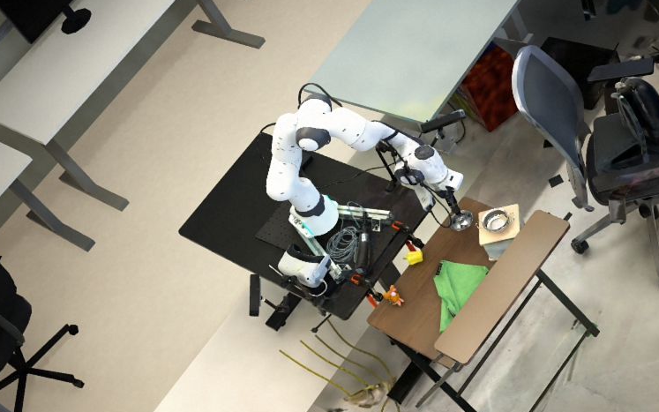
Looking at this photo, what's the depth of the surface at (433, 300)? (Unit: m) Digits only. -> 3.96
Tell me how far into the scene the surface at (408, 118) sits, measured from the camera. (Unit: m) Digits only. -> 4.57
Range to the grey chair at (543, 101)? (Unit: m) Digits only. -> 4.10
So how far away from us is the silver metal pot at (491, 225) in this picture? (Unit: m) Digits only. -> 3.91
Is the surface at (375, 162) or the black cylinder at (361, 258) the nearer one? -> black cylinder at (361, 258)
